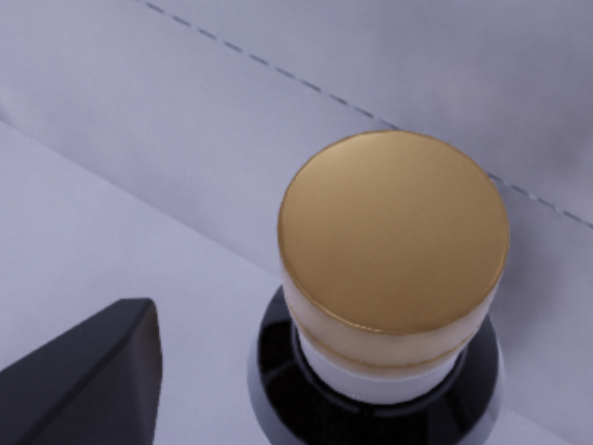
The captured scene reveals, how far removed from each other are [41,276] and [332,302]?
0.290 metres

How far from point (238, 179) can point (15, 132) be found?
6.36 inches

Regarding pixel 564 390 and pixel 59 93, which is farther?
pixel 59 93

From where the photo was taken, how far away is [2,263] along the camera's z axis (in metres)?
0.404

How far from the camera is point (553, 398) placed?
32.7cm

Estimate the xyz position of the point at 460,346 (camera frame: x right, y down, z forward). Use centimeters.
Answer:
(2.8, 2.1, 15.3)

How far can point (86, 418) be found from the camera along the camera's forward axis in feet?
0.263

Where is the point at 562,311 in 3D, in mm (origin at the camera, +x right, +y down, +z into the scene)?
(79, 26, 263)

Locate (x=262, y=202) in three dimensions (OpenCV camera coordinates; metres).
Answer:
(-0.013, -0.007, 0.329)

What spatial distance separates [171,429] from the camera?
368mm

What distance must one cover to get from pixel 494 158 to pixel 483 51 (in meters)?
0.038

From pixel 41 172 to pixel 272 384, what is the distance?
0.852 ft

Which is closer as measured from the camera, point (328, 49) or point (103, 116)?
point (328, 49)

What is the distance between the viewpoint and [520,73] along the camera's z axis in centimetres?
18.4

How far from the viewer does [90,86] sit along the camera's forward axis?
0.331m

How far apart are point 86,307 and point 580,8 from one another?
0.933ft

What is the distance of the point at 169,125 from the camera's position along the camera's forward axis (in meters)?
0.318

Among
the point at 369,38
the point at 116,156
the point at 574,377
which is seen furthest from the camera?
the point at 116,156

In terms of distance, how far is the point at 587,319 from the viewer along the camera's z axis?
259 mm

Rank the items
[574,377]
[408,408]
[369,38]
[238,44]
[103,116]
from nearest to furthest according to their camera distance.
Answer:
[408,408]
[369,38]
[238,44]
[574,377]
[103,116]

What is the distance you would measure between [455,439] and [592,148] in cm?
7.0

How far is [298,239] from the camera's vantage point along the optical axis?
0.141m

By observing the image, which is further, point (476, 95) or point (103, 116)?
point (103, 116)
